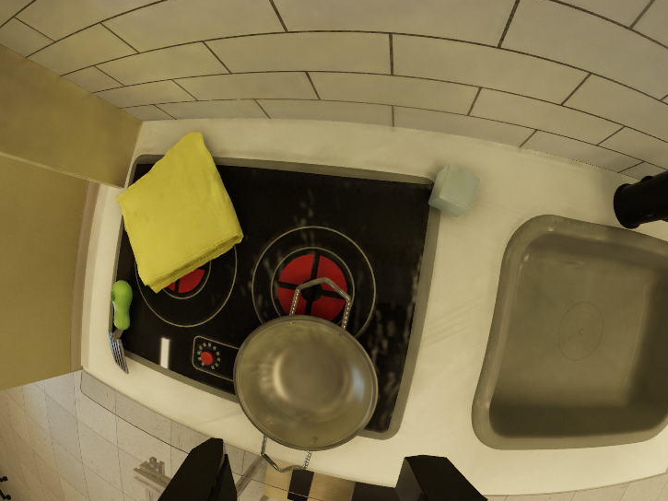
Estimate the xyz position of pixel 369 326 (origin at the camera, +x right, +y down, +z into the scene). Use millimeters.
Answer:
(25, 53, 223)

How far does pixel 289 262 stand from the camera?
0.234 meters

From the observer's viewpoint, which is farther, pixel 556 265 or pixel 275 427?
pixel 556 265

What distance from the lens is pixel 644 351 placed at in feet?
0.750

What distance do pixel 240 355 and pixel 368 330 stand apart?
0.292ft

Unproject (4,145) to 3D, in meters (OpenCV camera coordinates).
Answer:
(-0.229, -0.072, 0.136)

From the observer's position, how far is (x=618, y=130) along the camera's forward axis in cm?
14.0

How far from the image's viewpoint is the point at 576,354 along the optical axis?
25.3 centimetres

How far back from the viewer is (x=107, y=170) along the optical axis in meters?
0.244

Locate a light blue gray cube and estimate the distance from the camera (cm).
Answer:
(450, 191), 19.4 cm

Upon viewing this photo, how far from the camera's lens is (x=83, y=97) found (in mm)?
193

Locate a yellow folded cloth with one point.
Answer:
(186, 227)

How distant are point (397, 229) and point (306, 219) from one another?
0.065 m

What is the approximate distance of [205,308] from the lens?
9.63 inches

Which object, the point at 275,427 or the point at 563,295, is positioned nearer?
the point at 275,427

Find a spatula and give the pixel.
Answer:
(119, 296)

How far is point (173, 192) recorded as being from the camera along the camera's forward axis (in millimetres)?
247

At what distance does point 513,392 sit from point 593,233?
161mm

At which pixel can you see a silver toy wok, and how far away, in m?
[315,368], 0.226 m

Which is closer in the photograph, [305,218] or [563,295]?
[305,218]

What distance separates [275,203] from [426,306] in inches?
5.14
